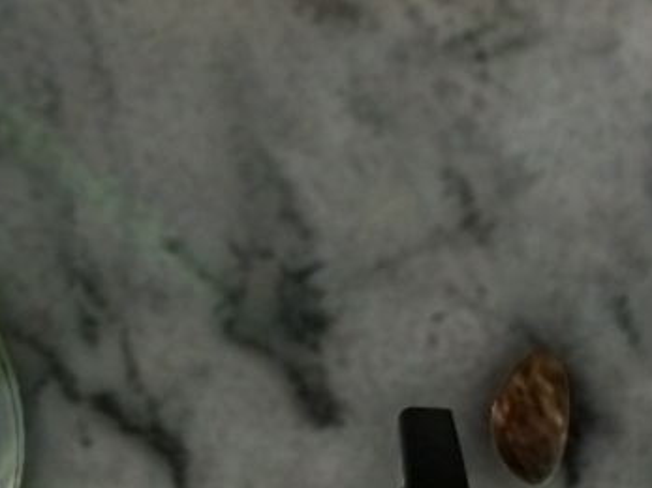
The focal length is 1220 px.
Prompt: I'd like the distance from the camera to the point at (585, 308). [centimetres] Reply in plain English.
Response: The camera sees the point at (585, 308) at a depth of 18.3 cm.

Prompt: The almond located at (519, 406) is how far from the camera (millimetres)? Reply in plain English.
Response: Along the camera's viewing axis, the almond located at (519, 406) is 179 mm out.

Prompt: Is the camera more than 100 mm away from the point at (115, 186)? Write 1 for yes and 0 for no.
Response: 1

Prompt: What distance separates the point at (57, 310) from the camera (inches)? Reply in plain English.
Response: In camera coordinates, the point at (57, 310) has a depth of 7.2 in.

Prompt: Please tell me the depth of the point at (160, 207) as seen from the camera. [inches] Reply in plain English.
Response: The estimated depth of the point at (160, 207) from the camera is 7.1 in.

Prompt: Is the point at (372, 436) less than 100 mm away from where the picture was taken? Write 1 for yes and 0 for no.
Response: 0

